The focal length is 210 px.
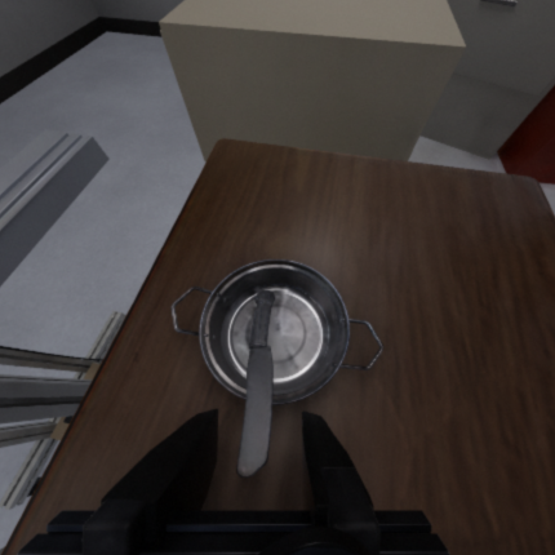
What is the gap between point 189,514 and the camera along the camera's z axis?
0.051 m

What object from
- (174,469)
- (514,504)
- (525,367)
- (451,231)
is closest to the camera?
(174,469)

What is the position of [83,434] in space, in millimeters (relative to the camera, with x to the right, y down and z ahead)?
(-128, 105, 135)

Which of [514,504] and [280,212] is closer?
[514,504]

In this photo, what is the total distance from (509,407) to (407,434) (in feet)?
0.254

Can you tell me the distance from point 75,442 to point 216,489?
0.323 feet

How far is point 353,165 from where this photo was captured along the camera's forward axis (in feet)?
0.867

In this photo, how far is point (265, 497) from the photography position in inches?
4.48

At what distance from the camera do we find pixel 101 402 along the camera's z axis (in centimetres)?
14.4

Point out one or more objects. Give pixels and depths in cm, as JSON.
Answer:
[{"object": "silver pot", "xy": [301, 327], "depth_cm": 16.3}, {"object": "grey knife", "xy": [254, 399], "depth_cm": 11.1}]

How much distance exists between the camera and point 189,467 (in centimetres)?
6.1

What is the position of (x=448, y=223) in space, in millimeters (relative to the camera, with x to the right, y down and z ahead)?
(178, -54, 215)

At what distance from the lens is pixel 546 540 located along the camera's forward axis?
0.322 ft

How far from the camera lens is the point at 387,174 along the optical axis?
0.255 m

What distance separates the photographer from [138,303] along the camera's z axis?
0.181 meters

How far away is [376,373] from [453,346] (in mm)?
68

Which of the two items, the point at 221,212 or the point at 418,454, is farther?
the point at 221,212

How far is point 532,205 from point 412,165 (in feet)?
0.434
